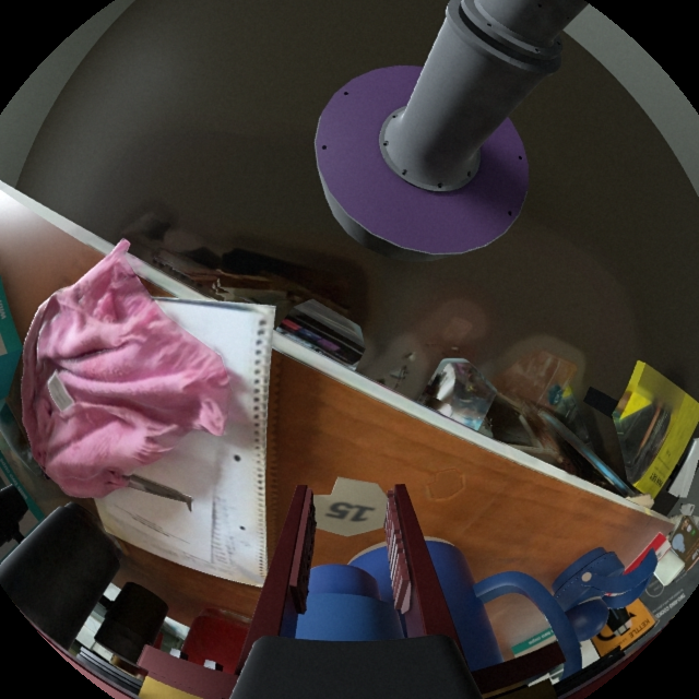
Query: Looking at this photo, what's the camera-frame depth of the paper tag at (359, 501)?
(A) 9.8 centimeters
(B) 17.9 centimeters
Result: A
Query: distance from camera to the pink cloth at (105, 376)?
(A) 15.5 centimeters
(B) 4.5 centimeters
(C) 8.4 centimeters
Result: A
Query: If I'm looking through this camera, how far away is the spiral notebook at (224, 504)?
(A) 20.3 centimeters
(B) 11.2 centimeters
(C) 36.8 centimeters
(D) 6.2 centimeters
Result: A
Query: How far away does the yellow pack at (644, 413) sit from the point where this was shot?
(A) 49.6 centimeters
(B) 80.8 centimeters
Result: A
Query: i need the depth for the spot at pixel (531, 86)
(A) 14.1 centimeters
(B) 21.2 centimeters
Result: B
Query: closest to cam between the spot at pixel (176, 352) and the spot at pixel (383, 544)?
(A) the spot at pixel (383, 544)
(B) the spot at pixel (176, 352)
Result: B
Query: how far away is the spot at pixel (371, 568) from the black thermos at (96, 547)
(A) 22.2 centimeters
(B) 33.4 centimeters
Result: B
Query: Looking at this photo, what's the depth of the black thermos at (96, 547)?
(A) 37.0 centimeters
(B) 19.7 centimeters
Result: B
